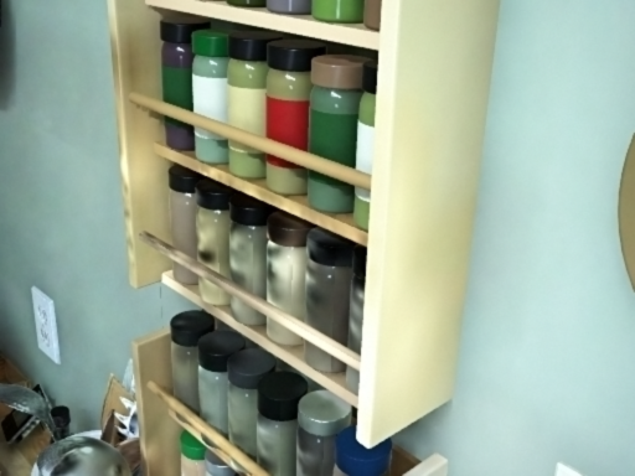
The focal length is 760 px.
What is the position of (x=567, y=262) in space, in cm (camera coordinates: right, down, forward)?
(15.5, 1.5, 47.0)

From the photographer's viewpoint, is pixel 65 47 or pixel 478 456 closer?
pixel 478 456

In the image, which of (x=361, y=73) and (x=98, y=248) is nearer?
(x=361, y=73)

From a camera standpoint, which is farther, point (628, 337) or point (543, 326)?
point (543, 326)

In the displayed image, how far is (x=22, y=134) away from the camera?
1082 millimetres

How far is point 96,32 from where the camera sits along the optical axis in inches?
33.33

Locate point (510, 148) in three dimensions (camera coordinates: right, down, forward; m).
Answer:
(0.122, -0.057, 0.480)

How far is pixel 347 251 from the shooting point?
0.544 meters

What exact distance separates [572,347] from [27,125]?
33.09 inches

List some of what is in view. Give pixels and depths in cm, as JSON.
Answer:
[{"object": "metal serving spoon", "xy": [24, 397], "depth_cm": 97.0}]

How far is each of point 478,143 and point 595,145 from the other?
78mm

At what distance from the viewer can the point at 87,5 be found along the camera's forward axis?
0.846 metres

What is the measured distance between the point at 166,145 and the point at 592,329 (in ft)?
1.290

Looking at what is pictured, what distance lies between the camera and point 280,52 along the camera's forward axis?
525 mm

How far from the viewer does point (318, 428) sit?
598 mm

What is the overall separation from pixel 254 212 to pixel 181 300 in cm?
28.6

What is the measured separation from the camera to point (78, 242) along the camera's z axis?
103.0 cm

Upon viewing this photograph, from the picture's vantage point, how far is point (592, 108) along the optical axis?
433mm
